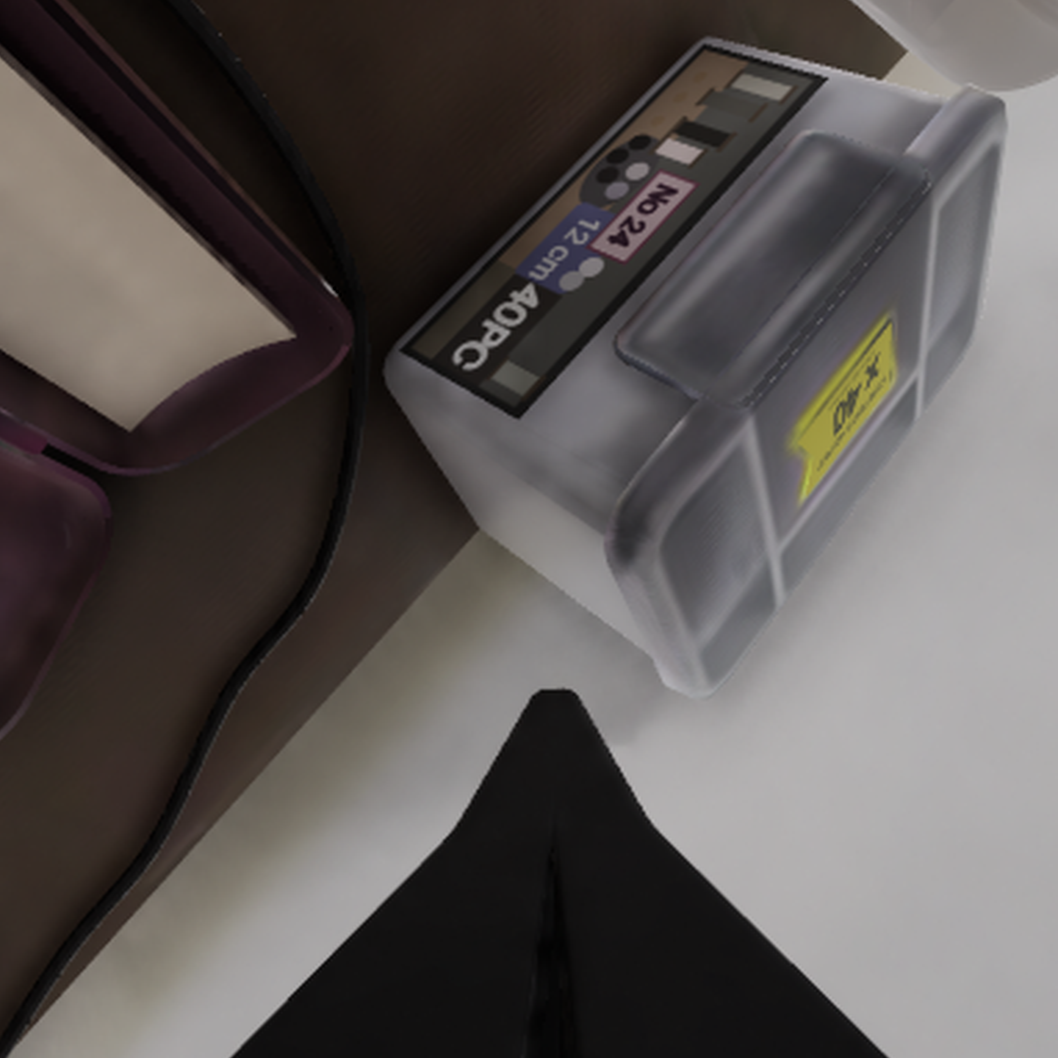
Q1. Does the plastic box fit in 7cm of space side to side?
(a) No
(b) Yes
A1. a

